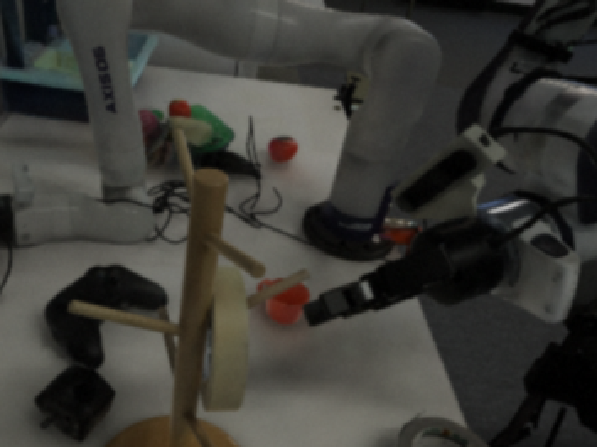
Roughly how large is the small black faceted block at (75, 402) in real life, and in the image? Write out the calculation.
Actual size ≈ 7.1 cm
Opposite edges: (52, 426), (102, 376)
Apparent size = sqrt((102 - 52)^2 + (426 - 376)^2) = 71 px
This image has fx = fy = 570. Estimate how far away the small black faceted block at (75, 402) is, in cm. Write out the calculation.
Depth = focal length * actual size / apparent size = 570 * 7.1 / 71 = 57.0 cm
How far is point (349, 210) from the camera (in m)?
0.902
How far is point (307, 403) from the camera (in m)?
0.665
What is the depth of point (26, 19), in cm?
123.3
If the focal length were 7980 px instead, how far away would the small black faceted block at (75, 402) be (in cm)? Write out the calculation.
Depth = focal length * actual size / apparent size = 7980 * 7.1 / 71 = 798.0 cm
